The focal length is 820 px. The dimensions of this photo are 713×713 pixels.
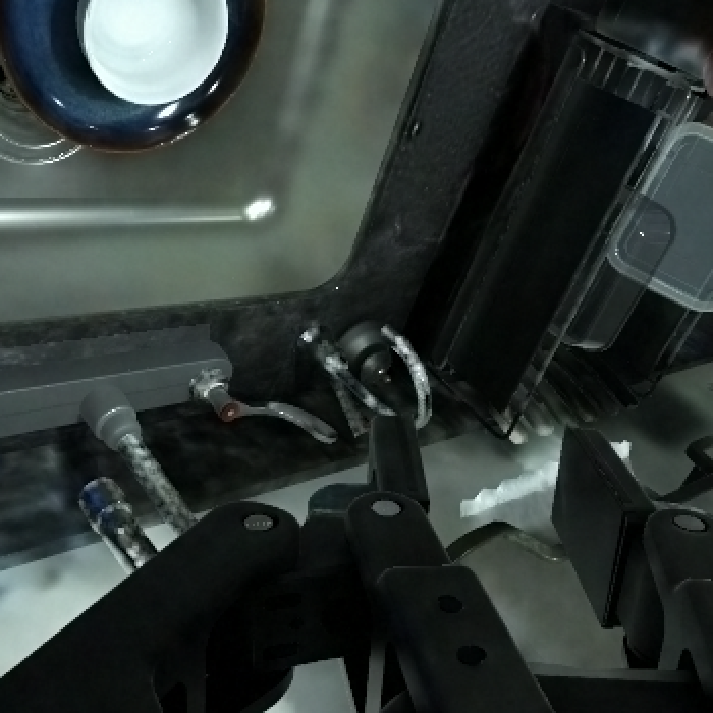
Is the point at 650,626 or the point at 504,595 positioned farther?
the point at 504,595

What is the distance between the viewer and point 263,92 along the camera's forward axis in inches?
30.66

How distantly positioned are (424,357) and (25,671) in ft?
2.623

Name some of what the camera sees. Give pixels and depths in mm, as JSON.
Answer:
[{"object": "black rectangular container", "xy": [540, 184], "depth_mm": 752}, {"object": "sink faucet", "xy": [131, 540], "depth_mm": 420}, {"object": "white bowl", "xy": [129, 33], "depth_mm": 652}]

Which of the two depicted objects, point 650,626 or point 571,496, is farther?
point 571,496

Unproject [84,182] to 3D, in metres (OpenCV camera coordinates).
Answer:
(-0.239, -0.153, 0.721)

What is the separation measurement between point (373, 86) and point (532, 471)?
14.74 inches

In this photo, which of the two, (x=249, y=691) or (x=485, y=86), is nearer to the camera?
(x=249, y=691)

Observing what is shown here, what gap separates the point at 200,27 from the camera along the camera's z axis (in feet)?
2.182

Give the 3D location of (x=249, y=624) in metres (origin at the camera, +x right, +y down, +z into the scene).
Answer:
(-0.015, 0.037, 0.115)

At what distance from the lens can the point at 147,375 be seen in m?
0.668

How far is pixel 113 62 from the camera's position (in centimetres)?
65.4

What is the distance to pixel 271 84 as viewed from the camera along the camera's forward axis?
2.554 ft

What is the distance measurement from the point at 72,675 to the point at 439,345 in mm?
878

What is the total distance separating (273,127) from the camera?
2.654ft

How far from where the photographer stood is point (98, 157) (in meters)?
0.718

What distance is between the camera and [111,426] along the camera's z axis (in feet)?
2.036

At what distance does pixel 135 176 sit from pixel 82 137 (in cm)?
8.3
